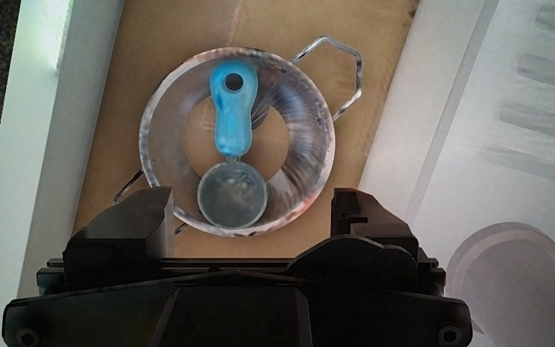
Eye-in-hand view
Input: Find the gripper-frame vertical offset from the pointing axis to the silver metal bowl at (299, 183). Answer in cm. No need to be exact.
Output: 2 centimeters down
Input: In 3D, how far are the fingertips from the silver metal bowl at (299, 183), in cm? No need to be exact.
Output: 14 centimeters
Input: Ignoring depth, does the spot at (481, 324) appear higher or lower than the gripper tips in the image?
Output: lower
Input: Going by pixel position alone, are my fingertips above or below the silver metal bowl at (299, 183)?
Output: below
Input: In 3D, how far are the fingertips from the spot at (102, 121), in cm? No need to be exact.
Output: 16 centimeters
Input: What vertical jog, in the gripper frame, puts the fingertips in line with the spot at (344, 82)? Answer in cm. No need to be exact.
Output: 3 centimeters up
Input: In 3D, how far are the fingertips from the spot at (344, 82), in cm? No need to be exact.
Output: 16 centimeters
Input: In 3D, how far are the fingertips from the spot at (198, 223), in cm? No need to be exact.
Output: 13 centimeters
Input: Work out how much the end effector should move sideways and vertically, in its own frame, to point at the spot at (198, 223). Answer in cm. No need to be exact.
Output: 3 centimeters left, 4 centimeters down
